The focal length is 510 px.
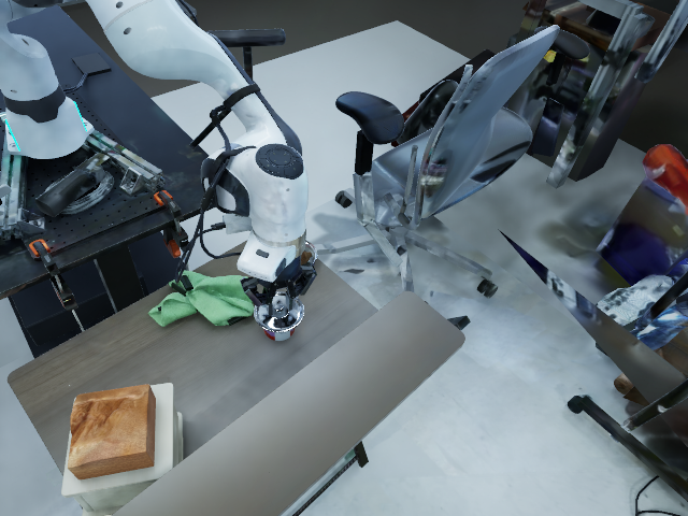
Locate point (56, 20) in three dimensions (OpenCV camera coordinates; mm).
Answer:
(-953, -785, 1696)

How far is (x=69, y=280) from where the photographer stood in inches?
64.23

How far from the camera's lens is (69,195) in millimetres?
1090

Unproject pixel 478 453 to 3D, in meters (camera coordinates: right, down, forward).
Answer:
(0.427, 0.618, 1.622)

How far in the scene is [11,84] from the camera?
1033 millimetres

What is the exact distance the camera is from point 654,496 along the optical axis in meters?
1.570

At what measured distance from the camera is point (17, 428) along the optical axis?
157.1cm

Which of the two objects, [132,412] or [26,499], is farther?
[26,499]

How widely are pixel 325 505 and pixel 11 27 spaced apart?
178.2cm

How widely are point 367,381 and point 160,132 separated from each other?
89.7 cm

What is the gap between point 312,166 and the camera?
8.342ft

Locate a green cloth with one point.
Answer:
[210,300]

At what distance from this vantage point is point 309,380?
2.717 feet

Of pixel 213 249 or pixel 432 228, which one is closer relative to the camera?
pixel 213 249

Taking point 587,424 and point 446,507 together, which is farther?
point 587,424

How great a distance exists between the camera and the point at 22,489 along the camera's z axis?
4.776 ft

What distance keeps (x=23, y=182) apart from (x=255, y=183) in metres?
0.711

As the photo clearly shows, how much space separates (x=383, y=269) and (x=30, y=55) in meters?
1.424
